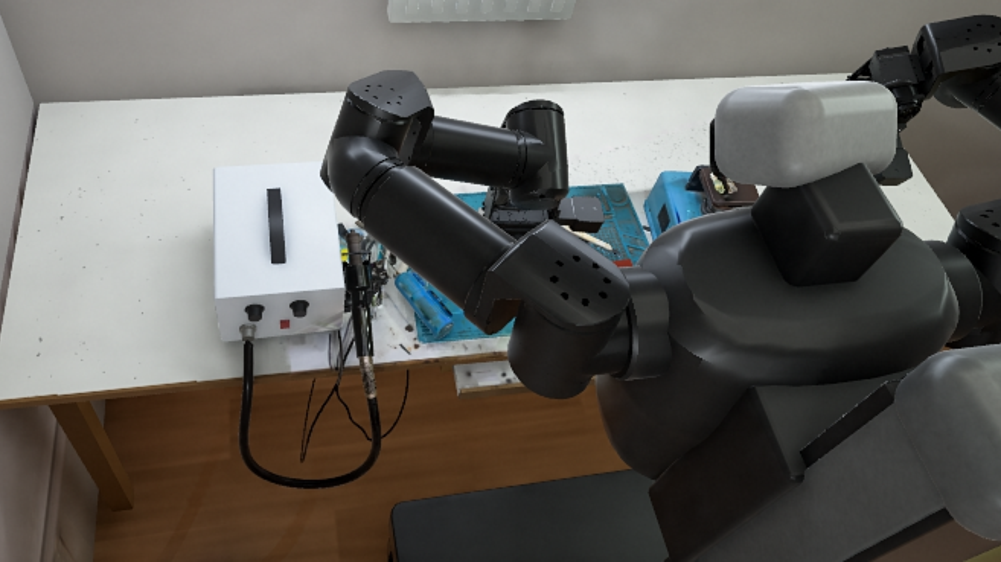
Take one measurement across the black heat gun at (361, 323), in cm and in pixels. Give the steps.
Physical size ≈ 16.2 cm
Opposite edges: (354, 254), (366, 362)
Apparent size = √((366 - 354)² + (362 - 254)²) = 109 px
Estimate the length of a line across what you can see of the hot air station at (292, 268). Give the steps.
Physical size ≈ 27.4 cm
Opposite edges: (286, 163), (296, 333)
Apparent size = √((296 - 286)² + (333 - 163)²) = 170 px
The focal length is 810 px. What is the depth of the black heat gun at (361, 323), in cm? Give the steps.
Distance from the camera = focal length · physical size / apparent size = 810 · 16.2 / 109 = 120.4 cm
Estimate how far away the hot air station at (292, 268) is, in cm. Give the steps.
Distance from the camera = focal length · physical size / apparent size = 810 · 27.4 / 170 = 130.6 cm
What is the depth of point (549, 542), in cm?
160.0
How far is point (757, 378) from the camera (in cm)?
69.4
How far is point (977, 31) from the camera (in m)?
1.037
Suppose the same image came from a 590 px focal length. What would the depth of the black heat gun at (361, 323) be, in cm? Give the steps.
Distance from the camera = focal length · physical size / apparent size = 590 · 16.2 / 109 = 87.7 cm
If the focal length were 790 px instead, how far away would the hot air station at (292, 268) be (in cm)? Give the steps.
Distance from the camera = focal length · physical size / apparent size = 790 · 27.4 / 170 = 127.3 cm
